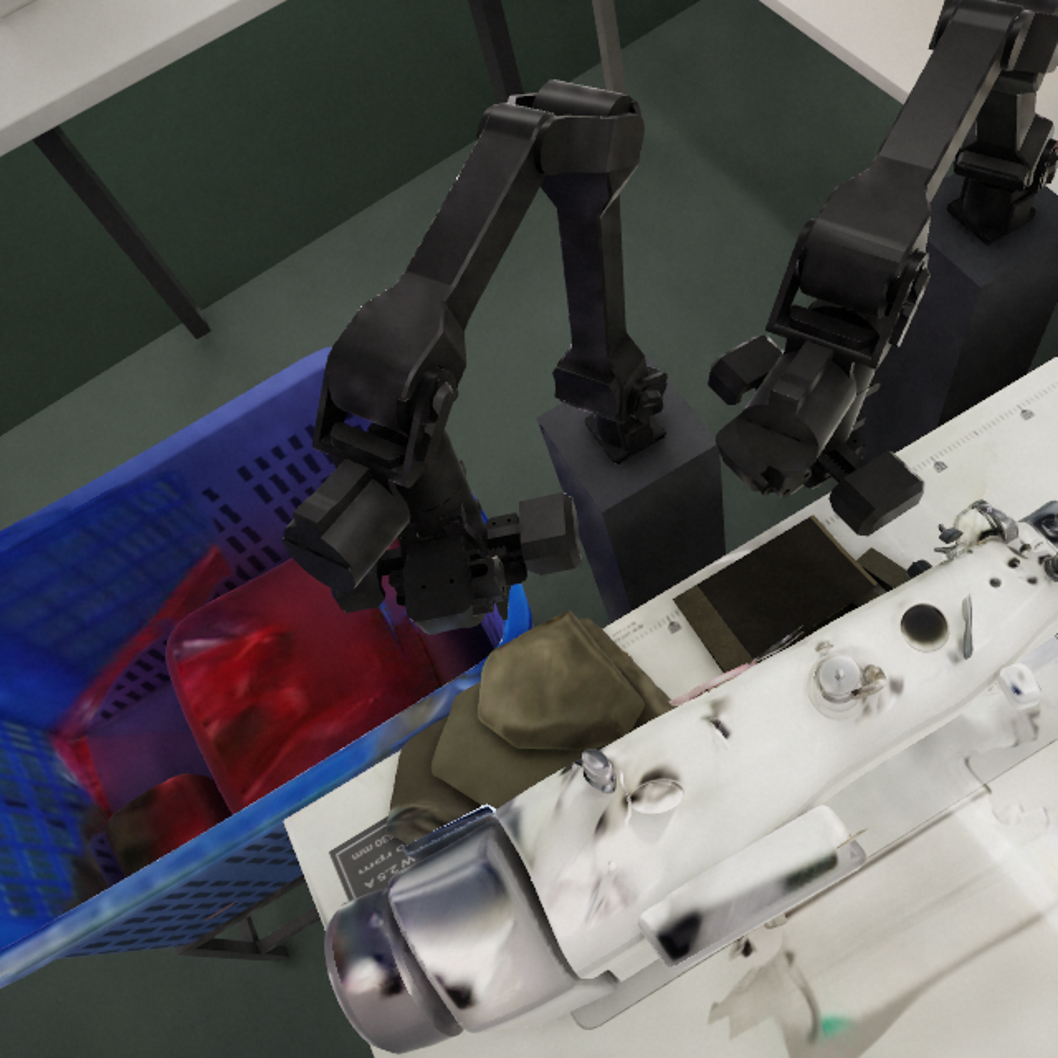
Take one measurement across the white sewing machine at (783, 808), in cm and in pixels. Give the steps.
True span ≈ 14.0 cm
Edge pixels: (712, 690), (830, 885)
Span in the image = sqrt((830 - 712)^2 + (885 - 690)^2) = 228 px
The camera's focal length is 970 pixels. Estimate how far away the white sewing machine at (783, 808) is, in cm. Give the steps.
Depth = focal length * true span / span in the image = 970 * 14.0 / 228 = 59.6 cm
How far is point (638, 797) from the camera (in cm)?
63.2
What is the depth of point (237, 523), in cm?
123.8
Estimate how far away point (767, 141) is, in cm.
209.2
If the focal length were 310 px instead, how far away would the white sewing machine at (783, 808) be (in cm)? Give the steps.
Depth = focal length * true span / span in the image = 310 * 14.0 / 228 = 19.0 cm
